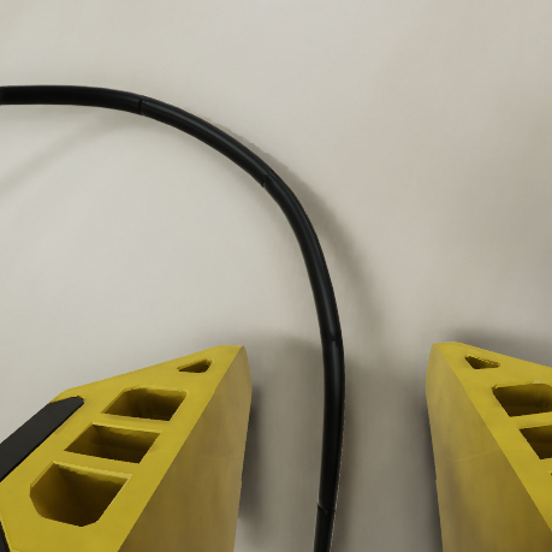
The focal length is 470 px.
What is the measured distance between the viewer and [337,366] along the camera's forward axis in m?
0.09

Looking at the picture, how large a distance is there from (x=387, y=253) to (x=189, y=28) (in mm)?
70

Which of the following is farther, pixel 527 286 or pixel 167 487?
pixel 527 286

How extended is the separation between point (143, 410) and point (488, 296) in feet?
0.25

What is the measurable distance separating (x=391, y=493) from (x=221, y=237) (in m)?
0.07

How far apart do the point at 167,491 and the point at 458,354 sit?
0.06 meters

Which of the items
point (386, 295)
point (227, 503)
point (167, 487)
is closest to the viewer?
point (167, 487)

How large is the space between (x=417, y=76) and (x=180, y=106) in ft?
0.18

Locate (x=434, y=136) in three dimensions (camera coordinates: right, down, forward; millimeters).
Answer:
(35, -30, 96)

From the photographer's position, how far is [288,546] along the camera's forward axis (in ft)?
0.36

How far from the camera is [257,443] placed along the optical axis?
0.11 meters

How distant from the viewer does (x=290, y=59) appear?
3.86 inches

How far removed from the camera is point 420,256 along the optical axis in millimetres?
99

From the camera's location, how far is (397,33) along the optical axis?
0.09 meters

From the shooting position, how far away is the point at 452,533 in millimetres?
72

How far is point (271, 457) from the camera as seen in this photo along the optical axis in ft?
0.35

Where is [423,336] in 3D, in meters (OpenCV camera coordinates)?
(0.032, 0.014, 0.101)

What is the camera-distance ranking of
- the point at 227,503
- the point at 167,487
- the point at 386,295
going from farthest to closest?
the point at 386,295
the point at 227,503
the point at 167,487

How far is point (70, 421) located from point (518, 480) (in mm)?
60

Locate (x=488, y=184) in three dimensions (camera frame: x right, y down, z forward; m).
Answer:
(0.047, -0.019, 0.096)

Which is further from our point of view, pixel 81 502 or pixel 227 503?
pixel 227 503

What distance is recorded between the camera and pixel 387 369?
0.335ft
